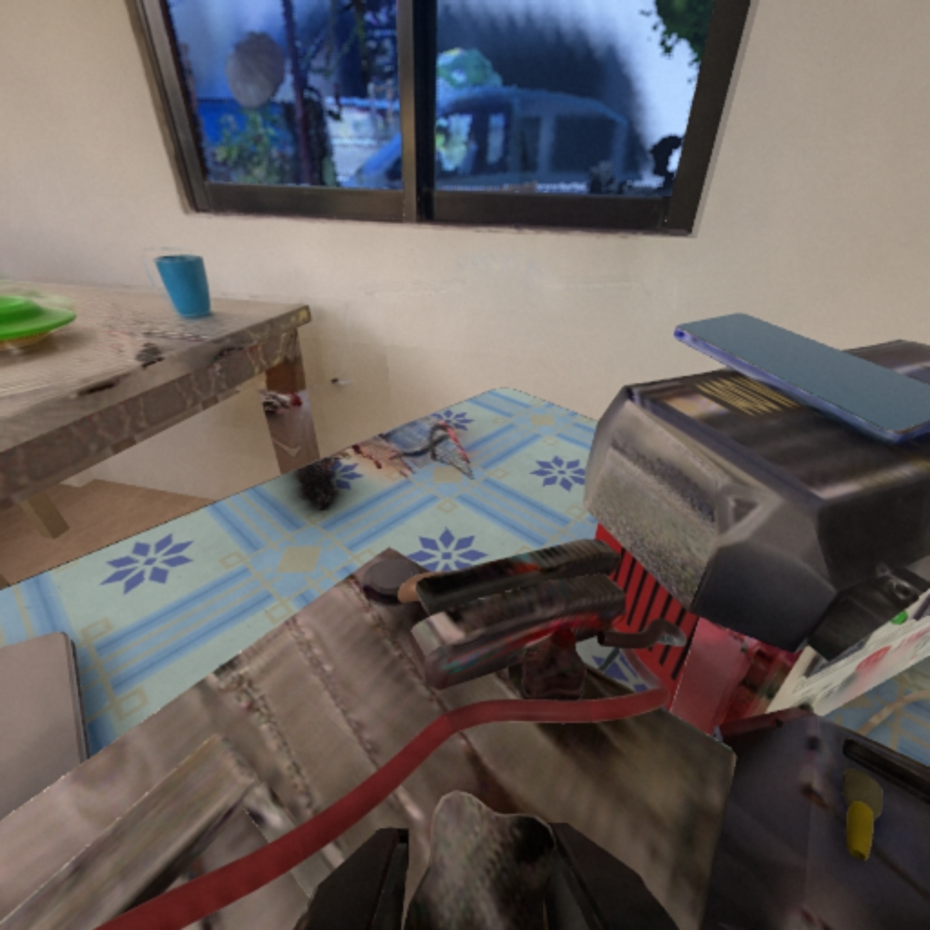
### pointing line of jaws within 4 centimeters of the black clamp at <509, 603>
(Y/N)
Y.

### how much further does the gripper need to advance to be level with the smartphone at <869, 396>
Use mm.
192

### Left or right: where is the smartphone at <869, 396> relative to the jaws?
right

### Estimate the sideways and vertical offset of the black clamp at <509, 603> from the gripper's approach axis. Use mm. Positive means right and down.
(10, -19)

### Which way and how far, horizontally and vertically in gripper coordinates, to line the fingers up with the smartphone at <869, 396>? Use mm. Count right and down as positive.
(236, -99)

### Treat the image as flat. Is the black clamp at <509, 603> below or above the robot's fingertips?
Above.

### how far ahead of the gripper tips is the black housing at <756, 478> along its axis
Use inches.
5.4

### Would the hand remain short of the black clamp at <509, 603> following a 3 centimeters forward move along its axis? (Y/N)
Y.

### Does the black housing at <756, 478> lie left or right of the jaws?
right

